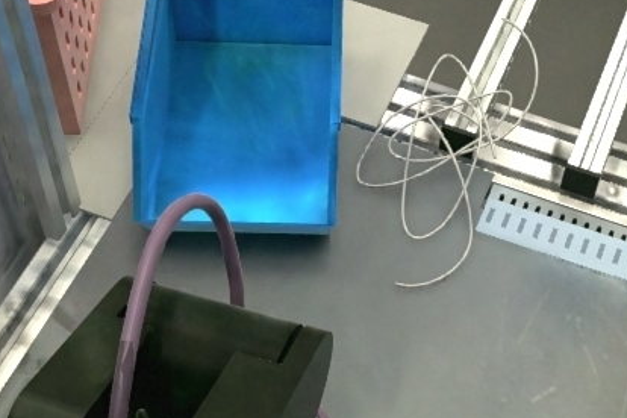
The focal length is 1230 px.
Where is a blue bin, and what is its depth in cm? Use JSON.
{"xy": [203, 114], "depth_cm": 109.0}
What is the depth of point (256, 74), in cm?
111.9
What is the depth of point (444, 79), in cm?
216.4
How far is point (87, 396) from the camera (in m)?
0.447
